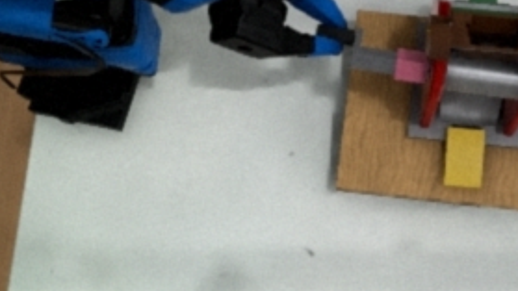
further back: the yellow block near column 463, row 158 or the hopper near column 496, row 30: yellow block
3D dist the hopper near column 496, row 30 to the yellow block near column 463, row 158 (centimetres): 11
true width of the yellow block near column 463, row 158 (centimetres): 3
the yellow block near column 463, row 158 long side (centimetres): 4
